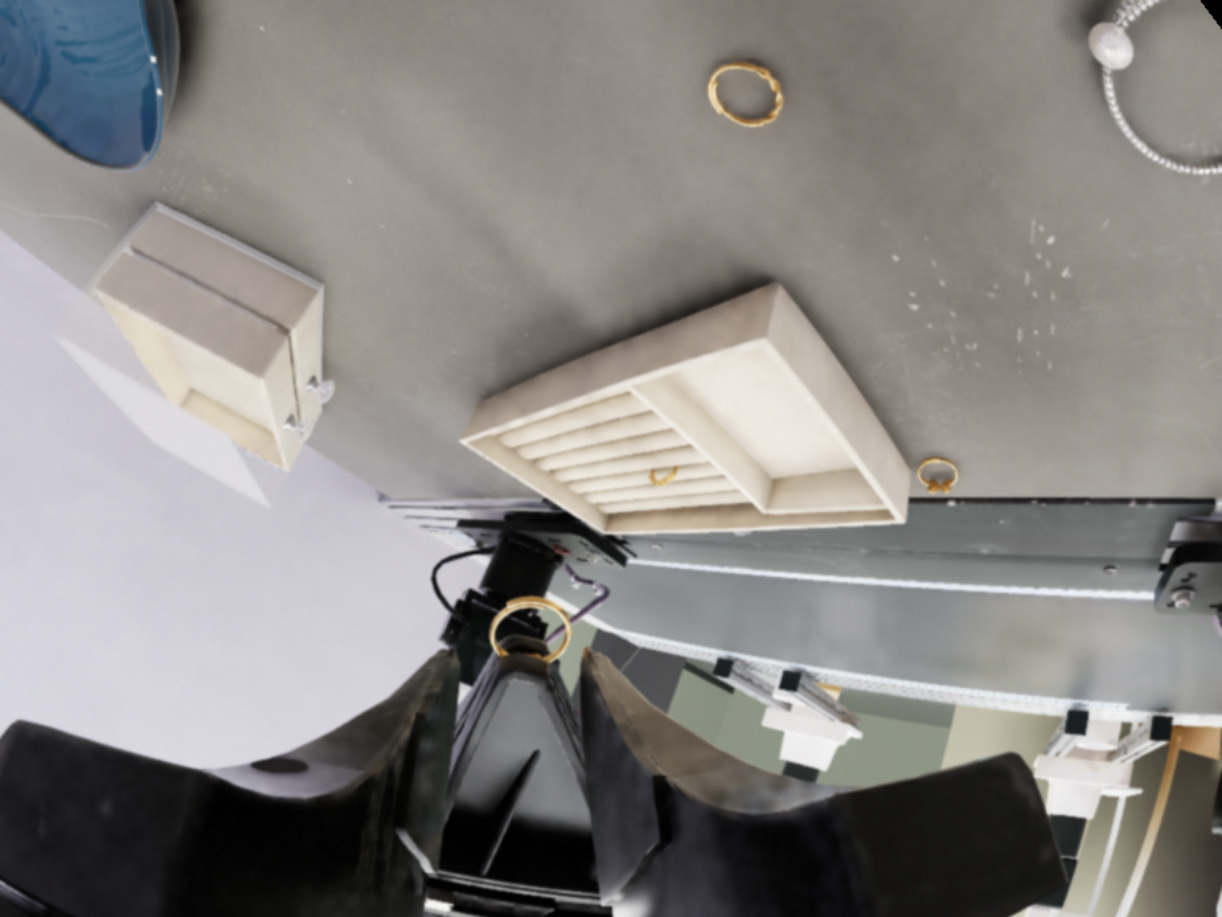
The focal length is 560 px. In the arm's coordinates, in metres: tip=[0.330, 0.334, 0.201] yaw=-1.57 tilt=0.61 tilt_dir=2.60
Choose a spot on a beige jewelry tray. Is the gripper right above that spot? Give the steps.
Beige jewelry tray: at (684, 393)
Going straight down, the gripper lands at: (678, 242)
Error right in the picture ≈ 0.026 m
Error up in the picture ≈ -0.082 m
Picture right, in the arm's axes = (cos(yaw), sin(yaw)) = (cos(-1.57), sin(-1.57)) = (0.001, -1.000)
Picture up, in the arm's axes = (-sin(yaw), cos(yaw)) = (1.000, 0.001)
Move = error right * picture right + error up * picture up = 0.026 * (0.001, -1.000) + (-0.082) * (1.000, 0.001) = (-0.082, -0.026) m
Target = tip + move = (0.330, 0.334) + (-0.082, -0.026) = (0.248, 0.308) m
Length of the move = sqrt((-0.082)^2 + (-0.026)^2) = 0.086 m
Lined up (within 0.02 m)? 0.086 >= 0.02, so no
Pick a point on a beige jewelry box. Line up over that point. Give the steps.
Beige jewelry box: at (183, 328)
Going straight down, the gripper lands at: (678, 242)
Error right in the picture ≈ -0.236 m
Error up in the picture ≈ -0.083 m
Picture right, in the arm's axes = (cos(yaw), sin(yaw)) = (cos(-1.57), sin(-1.57)) = (0.001, -1.000)
Picture up, in the arm's axes = (-sin(yaw), cos(yaw)) = (1.000, 0.001)
Move = error right * picture right + error up * picture up = -0.236 * (0.001, -1.000) + (-0.083) * (1.000, 0.001) = (-0.083, 0.236) m
Target = tip + move = (0.330, 0.334) + (-0.083, 0.236) = (0.247, 0.570) m
Length of the move = sqrt((-0.083)^2 + 0.236^2) = 0.250 m
Lined up before the move (within 0.02 m)? 0.250 >= 0.02, so no
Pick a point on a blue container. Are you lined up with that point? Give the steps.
Blue container: at (114, 89)
Going straight down, the gripper lands at: (678, 242)
Error right in the picture ≈ -0.277 m
Error up in the picture ≈ 0.038 m
Picture right, in the arm's axes = (cos(yaw), sin(yaw)) = (cos(-1.57), sin(-1.57)) = (0.001, -1.000)
Picture up, in the arm's axes = (-sin(yaw), cos(yaw)) = (1.000, 0.001)
Move = error right * picture right + error up * picture up = -0.277 * (0.001, -1.000) + 0.038 * (1.000, 0.001) = (0.038, 0.277) m
Target = tip + move = (0.330, 0.334) + (0.038, 0.277) = (0.368, 0.611) m
Length of the move = sqrt(0.038^2 + 0.277^2) = 0.280 m
Lined up (within 0.02 m)? 0.280 >= 0.02, so no
